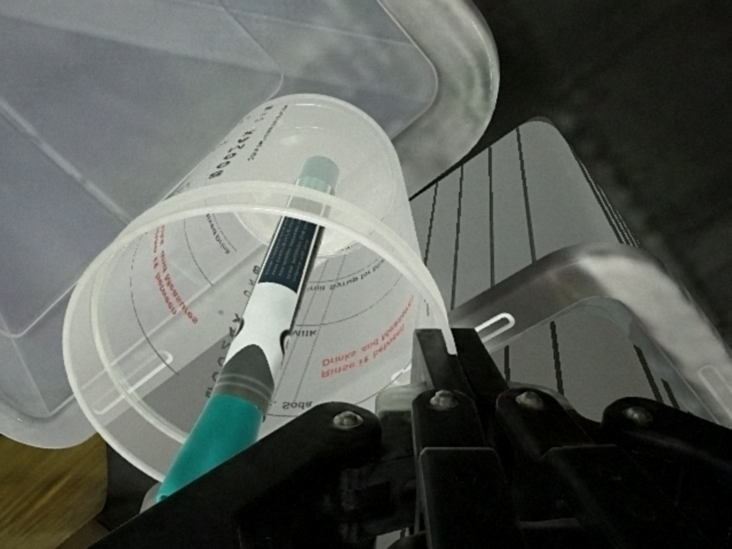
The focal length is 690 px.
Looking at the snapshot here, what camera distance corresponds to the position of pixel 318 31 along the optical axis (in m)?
0.33

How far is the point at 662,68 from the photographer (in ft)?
2.03

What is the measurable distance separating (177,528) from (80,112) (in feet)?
1.09

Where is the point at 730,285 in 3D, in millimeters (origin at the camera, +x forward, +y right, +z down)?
(732, 387, 12)

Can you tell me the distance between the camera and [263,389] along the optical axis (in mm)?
187

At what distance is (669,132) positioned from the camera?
0.65 meters

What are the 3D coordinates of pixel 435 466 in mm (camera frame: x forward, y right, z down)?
(99, 10, 28)

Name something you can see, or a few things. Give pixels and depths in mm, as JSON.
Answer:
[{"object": "marker pen", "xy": [291, 262], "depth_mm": 210}]

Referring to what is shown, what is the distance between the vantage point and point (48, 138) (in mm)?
383

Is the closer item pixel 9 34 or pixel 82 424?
pixel 9 34

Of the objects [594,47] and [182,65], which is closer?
[182,65]

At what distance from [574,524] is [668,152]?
0.64m

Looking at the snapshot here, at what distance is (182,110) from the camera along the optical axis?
0.36 meters

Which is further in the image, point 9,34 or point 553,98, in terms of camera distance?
point 553,98

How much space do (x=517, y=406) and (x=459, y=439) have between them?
1.7 centimetres

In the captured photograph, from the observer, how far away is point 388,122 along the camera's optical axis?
0.35 m

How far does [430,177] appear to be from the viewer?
359 mm
